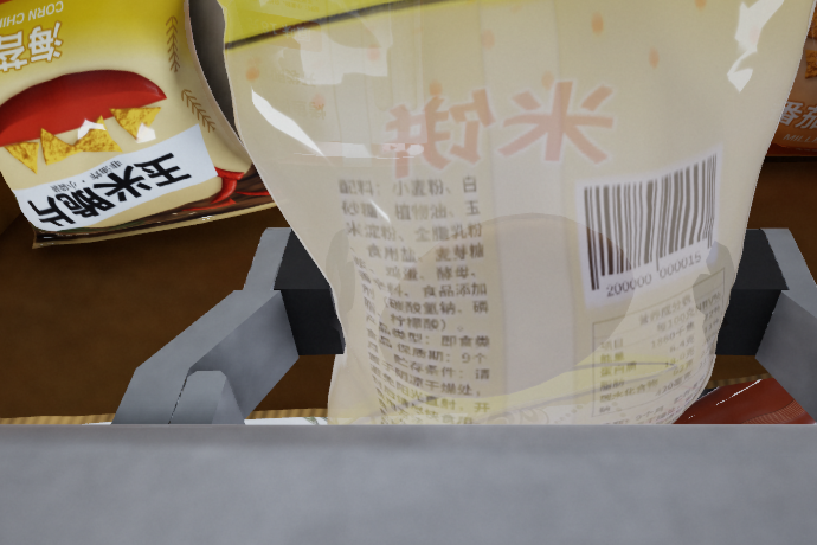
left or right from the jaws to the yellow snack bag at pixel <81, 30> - left
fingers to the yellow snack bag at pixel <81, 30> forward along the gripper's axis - 0.067 m
